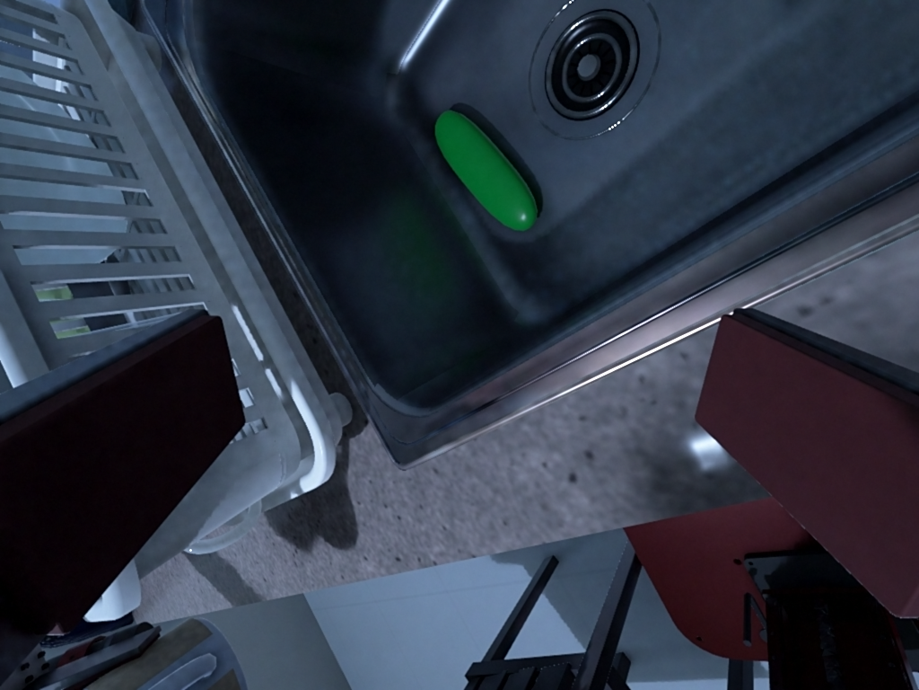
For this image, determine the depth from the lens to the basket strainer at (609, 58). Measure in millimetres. 343 millimetres or so.
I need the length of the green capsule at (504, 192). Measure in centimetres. 14.9 centimetres end to end.
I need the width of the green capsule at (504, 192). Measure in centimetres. It measures about 4.6 centimetres.
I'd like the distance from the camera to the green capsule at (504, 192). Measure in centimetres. I'd say 38.2 centimetres.
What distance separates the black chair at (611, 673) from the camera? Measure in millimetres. Roughly 777 millimetres from the viewpoint.
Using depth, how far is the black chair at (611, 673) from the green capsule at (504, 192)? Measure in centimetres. Around 91.2 centimetres, point to point.
